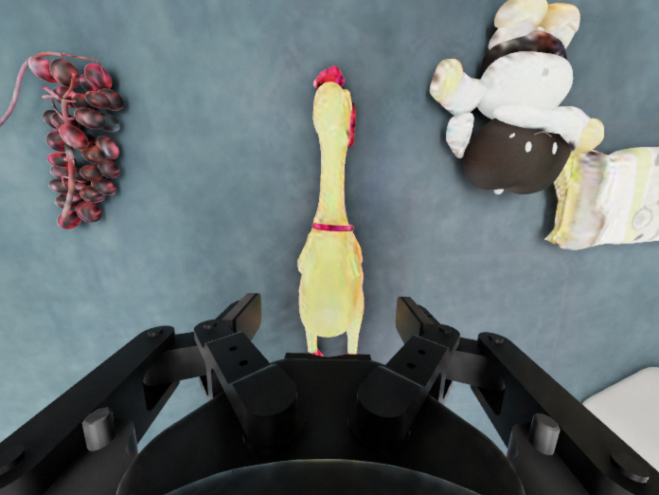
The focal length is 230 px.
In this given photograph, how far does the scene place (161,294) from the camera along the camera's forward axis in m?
0.28

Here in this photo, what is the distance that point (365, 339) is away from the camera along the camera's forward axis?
29.1 centimetres

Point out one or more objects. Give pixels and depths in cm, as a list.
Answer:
- yellow rubber chicken [329, 301]: 21.1 cm

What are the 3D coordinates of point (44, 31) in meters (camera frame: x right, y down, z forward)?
(-0.276, -0.208, 0.236)

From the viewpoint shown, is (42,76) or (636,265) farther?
(636,265)

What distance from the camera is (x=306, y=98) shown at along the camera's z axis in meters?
0.24

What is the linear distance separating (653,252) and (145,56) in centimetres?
61.4

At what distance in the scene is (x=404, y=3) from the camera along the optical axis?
229mm

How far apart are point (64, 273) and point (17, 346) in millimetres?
123

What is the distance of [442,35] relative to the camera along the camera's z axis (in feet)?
0.77

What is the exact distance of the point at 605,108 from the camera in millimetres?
243

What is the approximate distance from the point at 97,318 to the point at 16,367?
13.2 centimetres

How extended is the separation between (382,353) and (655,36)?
447 millimetres

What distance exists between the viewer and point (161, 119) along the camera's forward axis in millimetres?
249

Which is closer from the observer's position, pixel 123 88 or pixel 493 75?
pixel 493 75

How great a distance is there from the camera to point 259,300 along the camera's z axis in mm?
141

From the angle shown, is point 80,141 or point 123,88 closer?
point 80,141

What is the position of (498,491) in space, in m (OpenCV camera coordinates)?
(0.032, 0.046, 0.041)
